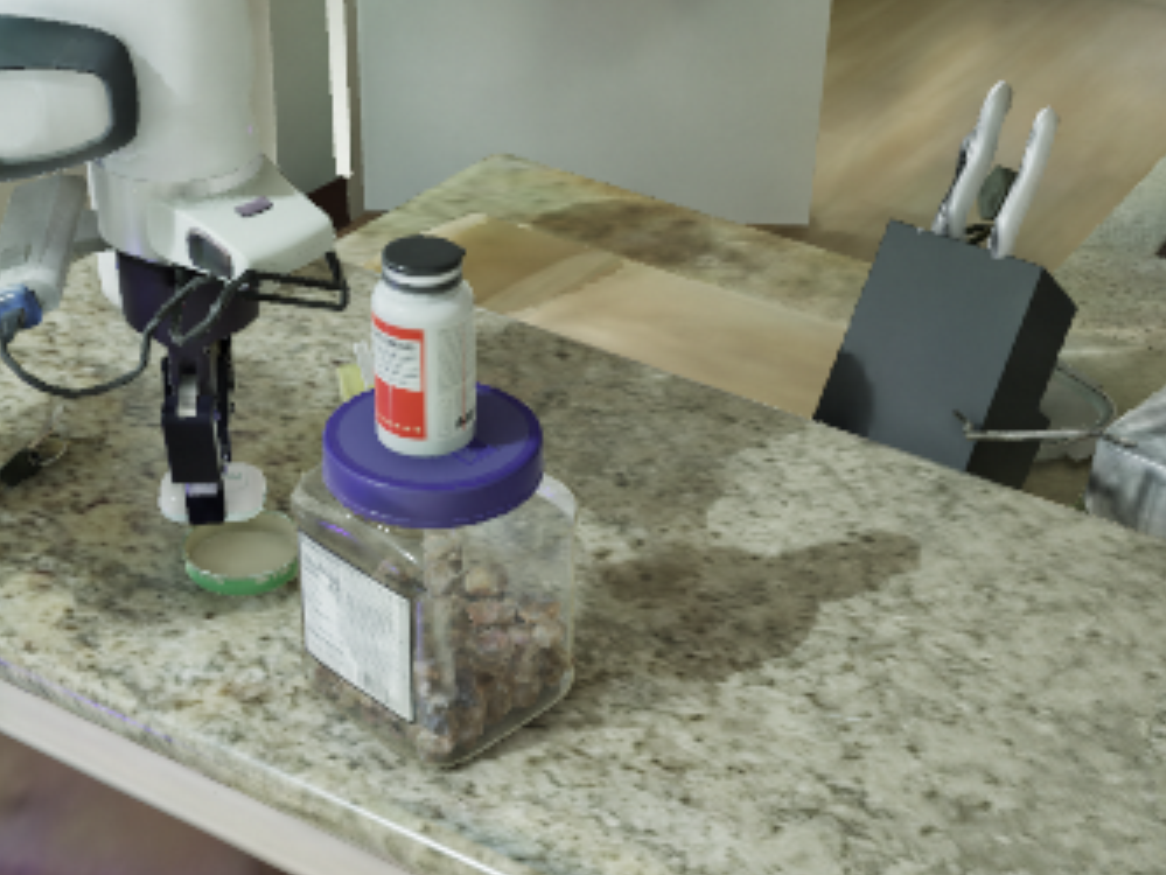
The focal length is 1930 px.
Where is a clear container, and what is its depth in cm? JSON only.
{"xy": [390, 607], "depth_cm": 99.4}
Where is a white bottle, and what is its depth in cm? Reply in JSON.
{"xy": [439, 414], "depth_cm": 97.4}
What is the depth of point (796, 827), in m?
1.032
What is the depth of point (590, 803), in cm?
103.5
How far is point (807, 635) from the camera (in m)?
1.174
